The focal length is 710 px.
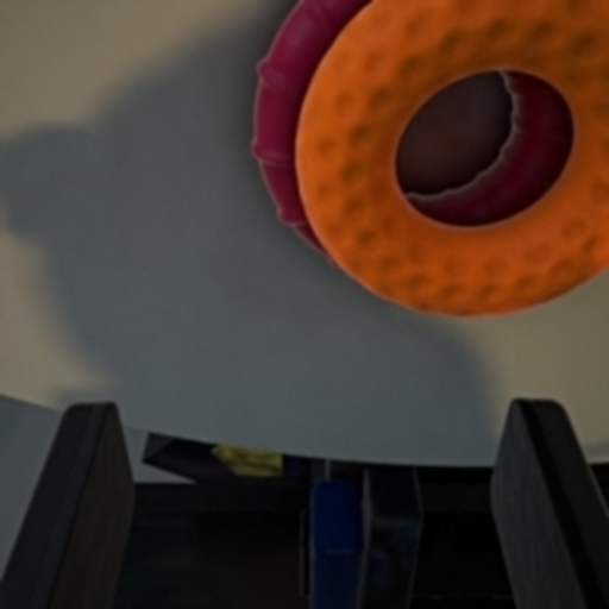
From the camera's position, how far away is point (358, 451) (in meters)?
0.278

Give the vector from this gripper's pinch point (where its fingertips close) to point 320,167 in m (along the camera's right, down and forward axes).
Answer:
(0.002, -0.049, 0.056)

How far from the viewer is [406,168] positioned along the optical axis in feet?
0.680

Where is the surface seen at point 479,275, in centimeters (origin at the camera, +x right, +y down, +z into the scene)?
(4.3, -0.7, 17.6)

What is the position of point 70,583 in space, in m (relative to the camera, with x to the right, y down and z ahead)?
(-0.025, 0.030, 0.077)

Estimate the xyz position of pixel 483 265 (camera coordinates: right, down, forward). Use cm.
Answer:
(4.4, -1.0, 17.6)

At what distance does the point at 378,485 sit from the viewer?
33.1 cm

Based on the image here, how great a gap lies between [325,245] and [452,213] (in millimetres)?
41

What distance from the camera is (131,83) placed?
7.59 inches

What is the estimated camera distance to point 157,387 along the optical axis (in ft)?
0.849

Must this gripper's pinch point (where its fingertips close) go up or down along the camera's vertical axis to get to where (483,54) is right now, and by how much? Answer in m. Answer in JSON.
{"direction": "up", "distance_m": 0.068}

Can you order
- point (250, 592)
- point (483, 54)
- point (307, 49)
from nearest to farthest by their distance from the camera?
1. point (483, 54)
2. point (307, 49)
3. point (250, 592)

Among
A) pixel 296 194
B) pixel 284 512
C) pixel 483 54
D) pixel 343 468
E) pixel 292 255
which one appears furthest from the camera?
pixel 284 512

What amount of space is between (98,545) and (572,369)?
20.5 cm

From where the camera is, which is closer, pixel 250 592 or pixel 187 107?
pixel 187 107

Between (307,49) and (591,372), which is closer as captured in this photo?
(307,49)

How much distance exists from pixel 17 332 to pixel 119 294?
1.61 inches

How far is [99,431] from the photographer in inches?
3.47

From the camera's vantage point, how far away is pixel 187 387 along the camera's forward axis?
0.849ft

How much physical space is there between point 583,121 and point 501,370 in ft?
0.377

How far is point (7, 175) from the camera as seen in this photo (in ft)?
0.686

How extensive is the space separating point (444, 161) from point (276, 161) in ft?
0.175

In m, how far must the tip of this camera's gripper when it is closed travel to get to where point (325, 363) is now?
0.149

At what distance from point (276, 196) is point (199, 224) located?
3.6 cm

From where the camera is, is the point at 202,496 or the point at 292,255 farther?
the point at 202,496

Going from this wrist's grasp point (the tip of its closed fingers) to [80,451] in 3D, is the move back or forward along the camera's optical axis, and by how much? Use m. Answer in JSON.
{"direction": "back", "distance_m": 0.018}

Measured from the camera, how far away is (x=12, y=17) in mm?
183
